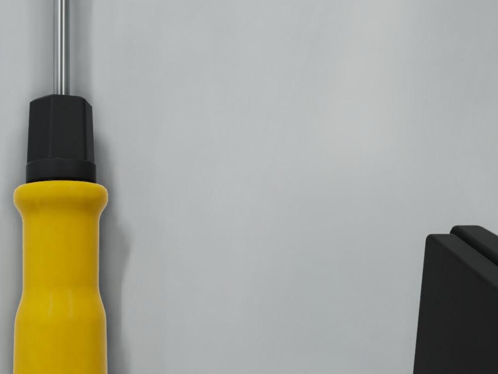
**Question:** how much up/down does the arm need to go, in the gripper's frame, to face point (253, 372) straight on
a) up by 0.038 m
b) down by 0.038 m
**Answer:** b

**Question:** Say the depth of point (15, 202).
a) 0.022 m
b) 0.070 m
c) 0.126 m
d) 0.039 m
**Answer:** c

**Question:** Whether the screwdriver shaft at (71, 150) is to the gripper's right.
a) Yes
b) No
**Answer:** b

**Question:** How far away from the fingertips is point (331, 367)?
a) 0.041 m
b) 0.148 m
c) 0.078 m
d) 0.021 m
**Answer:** c

